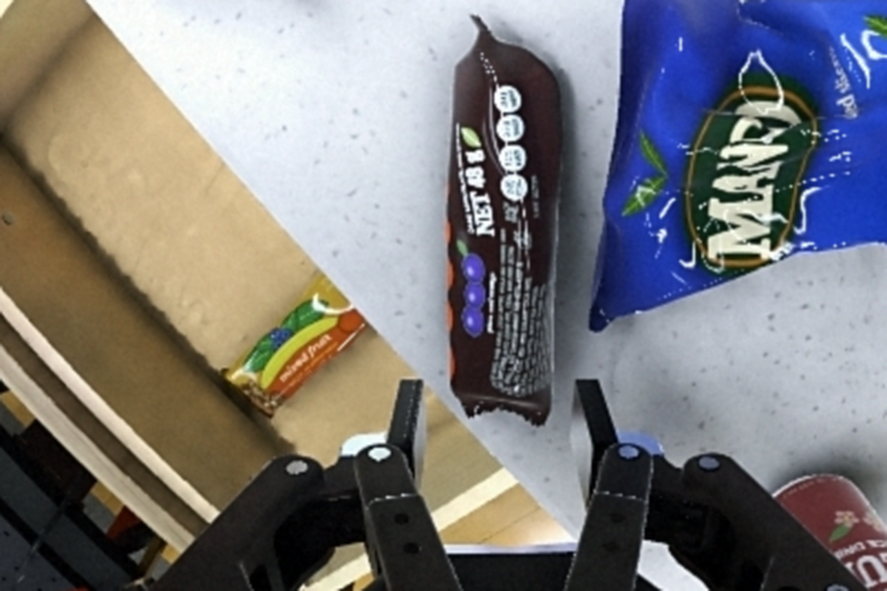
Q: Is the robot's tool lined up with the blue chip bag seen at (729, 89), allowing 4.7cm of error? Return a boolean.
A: False
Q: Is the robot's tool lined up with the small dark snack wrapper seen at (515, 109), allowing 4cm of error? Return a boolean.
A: False
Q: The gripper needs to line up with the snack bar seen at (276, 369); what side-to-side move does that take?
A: Left: 0.125m.
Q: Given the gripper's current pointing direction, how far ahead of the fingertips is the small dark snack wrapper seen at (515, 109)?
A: 0.018m.
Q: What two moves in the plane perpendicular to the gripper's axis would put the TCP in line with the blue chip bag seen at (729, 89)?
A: Right: 0.062m / up: 0.094m.
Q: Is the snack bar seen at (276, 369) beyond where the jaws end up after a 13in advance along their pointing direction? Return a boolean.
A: False
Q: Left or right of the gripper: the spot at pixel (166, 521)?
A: Left.
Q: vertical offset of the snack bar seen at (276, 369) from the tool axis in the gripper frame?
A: Down: 0.076m.
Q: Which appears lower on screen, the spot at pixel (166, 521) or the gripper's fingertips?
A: The spot at pixel (166, 521).
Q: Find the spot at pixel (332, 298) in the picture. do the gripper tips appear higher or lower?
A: Lower.
